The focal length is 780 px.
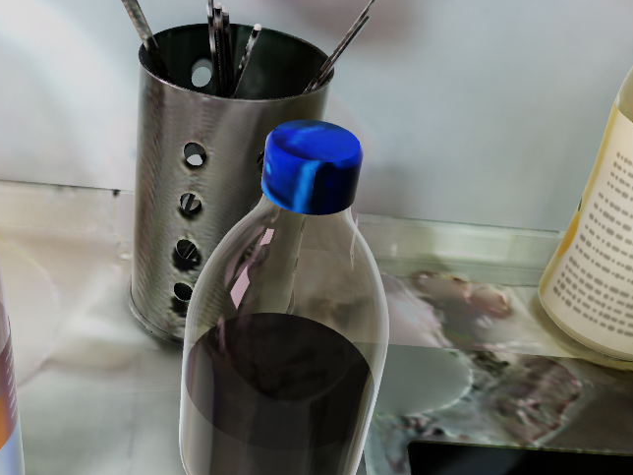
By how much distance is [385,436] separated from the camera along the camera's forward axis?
0.414m

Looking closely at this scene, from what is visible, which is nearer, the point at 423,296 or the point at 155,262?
the point at 155,262

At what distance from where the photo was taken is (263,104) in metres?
0.361

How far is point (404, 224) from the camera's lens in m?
0.534

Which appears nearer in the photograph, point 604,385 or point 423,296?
point 604,385

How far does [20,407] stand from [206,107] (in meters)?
0.183

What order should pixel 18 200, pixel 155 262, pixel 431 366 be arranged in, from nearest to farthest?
pixel 155 262 → pixel 431 366 → pixel 18 200

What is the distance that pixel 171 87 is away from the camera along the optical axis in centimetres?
36.2

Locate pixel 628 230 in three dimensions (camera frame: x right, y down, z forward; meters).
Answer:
(0.174, -0.004, 0.450)

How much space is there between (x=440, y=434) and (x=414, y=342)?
7.3cm

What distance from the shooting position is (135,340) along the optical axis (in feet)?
1.470

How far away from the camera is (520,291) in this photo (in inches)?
21.30

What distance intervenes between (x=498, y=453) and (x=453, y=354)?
69mm

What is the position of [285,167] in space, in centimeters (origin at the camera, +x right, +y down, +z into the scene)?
(-1.1, -2.5, 28.2)

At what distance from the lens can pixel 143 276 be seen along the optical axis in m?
0.443

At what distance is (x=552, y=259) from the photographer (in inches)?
20.15

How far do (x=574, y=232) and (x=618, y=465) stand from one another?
0.449 ft
